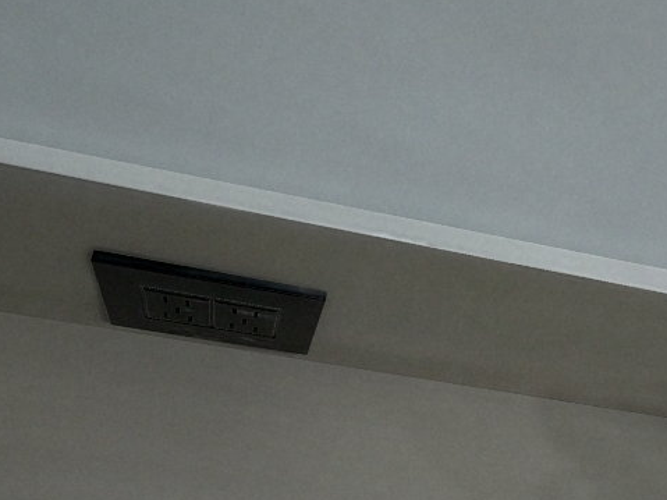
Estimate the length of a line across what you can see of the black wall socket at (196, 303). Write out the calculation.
Physical size ≈ 12.1 cm
Endpoints: (98, 286), (317, 325)
Apparent size = √((317 − 98)² + (325 − 286)²) = 222 px
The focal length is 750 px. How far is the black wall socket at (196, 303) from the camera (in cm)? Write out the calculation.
Distance = focal length × physical size / apparent size = 750 × 12.1 / 222 = 40.9 cm
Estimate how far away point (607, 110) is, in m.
0.282
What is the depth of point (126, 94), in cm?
29.2
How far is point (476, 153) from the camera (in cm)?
31.2
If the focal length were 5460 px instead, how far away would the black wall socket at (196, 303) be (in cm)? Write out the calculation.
Distance = focal length × physical size / apparent size = 5460 × 12.1 / 222 = 297.6 cm
